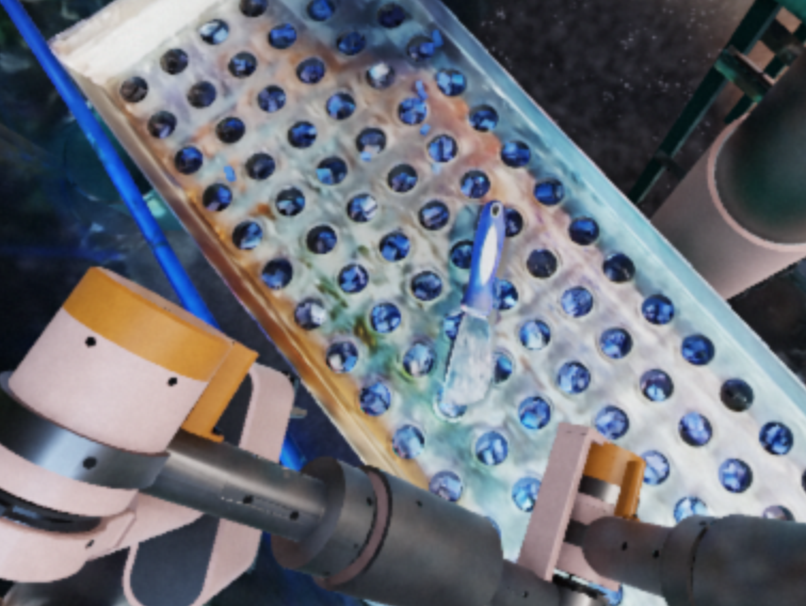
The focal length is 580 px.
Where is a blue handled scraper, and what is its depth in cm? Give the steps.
Location: (463, 380)
Edges: (462, 405), (503, 205)
Span in pixels = √((503 − 462)² + (405 − 205)²) = 204 px
True span ≈ 21.2 cm
Depth = focal length × true span ÷ span in pixels = 580 × 21.2 ÷ 204 = 60.3 cm
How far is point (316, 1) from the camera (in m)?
0.680
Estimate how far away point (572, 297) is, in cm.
61.0
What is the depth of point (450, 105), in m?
0.650
